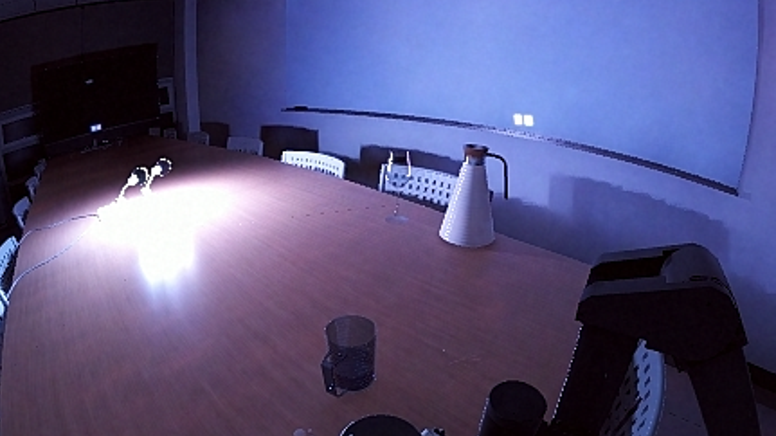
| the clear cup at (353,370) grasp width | 7.2 cm |
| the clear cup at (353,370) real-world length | 11.8 cm |
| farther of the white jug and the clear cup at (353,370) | the white jug |
